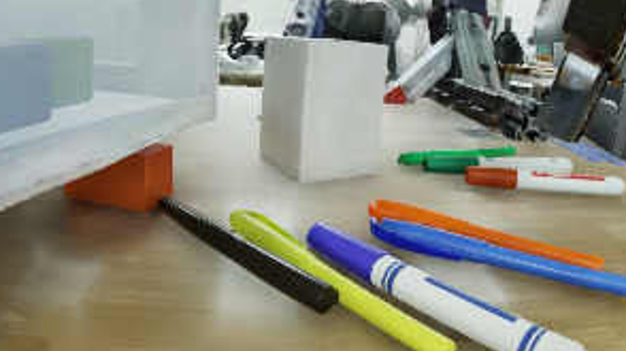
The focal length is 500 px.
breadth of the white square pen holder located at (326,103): 8.8 centimeters
